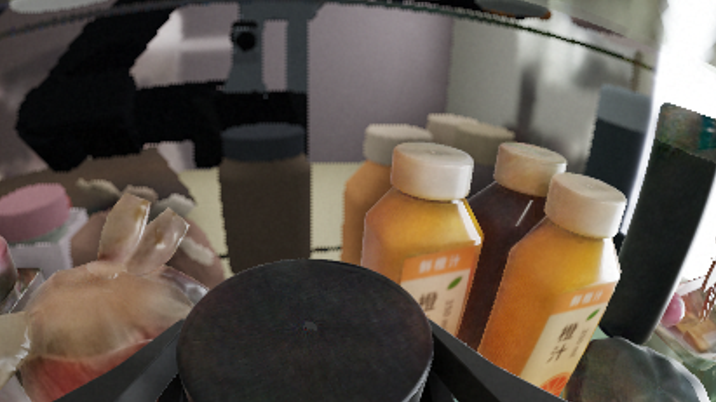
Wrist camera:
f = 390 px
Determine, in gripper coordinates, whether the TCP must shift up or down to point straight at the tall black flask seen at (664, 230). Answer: down
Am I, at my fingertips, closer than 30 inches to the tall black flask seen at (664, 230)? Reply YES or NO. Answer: YES
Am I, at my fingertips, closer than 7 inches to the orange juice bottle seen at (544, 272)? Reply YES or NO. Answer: YES
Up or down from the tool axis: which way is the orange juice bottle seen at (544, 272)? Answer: down
